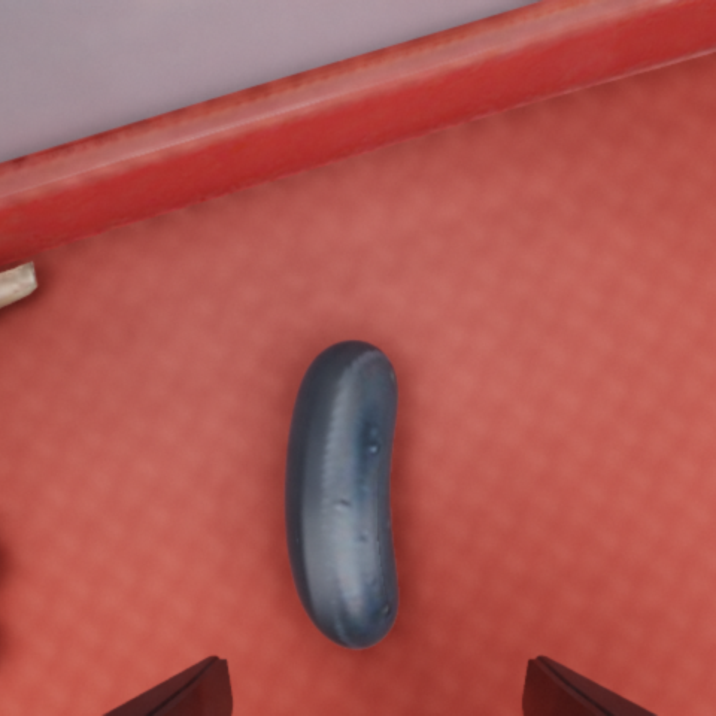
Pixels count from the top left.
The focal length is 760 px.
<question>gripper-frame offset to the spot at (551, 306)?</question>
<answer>Move 1.7 inches to the right, 0.7 inches up and 3.6 inches forward.</answer>
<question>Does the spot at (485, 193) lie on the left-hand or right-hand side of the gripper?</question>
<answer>Right.</answer>
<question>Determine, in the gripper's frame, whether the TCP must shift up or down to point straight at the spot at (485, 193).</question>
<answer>For pointing at the spot at (485, 193), the required vertical shift in the end effector's frame is up.</answer>
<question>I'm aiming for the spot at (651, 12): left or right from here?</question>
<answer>For the spot at (651, 12), it's right.</answer>
